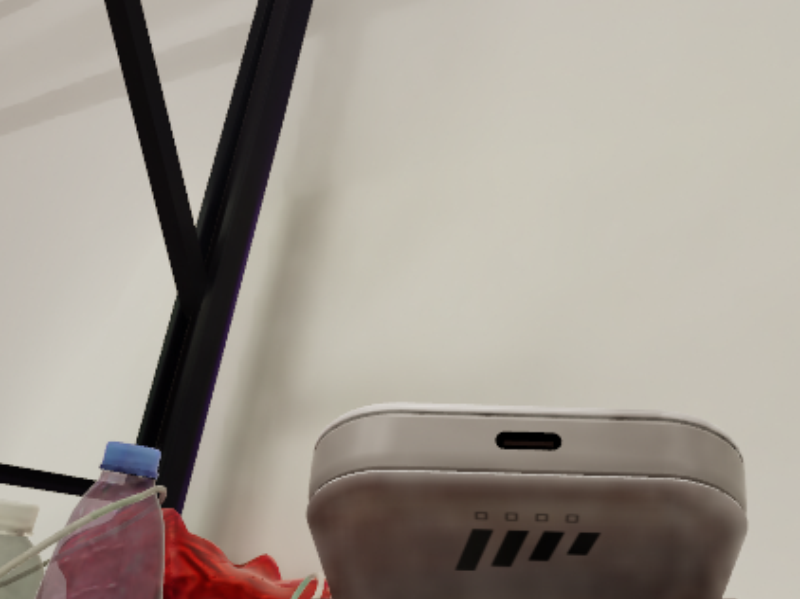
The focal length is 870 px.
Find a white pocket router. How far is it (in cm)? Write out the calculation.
Pixel: (490, 529)
Edges: (324, 572), (731, 572)
Apparent span = 731 − 324 = 407 px
Actual span ≈ 5.9 cm
Depth = focal length × actual span / apparent span = 870 × 5.9 / 407 = 12.6 cm
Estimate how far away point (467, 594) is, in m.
0.130
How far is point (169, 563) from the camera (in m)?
0.551
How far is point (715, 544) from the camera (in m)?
0.118
